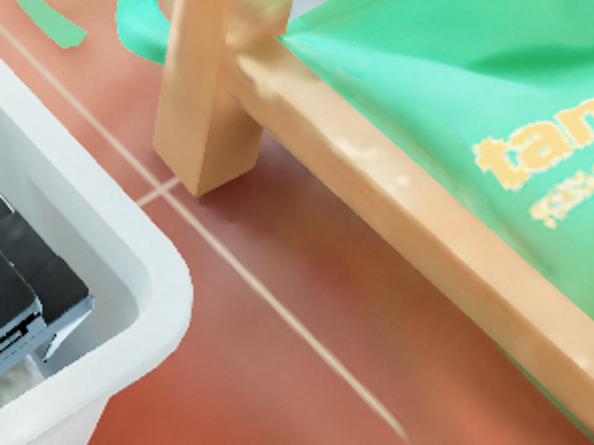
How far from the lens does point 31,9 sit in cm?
85.8

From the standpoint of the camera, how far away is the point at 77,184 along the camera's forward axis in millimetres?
654

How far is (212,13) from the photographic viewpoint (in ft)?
2.41

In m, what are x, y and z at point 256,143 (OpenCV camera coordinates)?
(-0.019, -0.037, 0.826)

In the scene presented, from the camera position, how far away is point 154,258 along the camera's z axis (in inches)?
25.21

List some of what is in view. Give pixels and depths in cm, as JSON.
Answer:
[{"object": "brown wooden table", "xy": [206, 93], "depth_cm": 77.2}]

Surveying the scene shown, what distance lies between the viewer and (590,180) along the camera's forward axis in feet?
2.38

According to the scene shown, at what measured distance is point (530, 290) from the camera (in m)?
0.70

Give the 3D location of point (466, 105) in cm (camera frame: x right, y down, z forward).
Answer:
(7.3, -5.1, 76.2)

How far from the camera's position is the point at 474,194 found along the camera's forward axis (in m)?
0.75

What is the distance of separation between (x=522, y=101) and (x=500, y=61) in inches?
1.69

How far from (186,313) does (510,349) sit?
15.1cm

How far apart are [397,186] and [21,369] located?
0.559 ft

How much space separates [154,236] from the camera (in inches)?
25.43
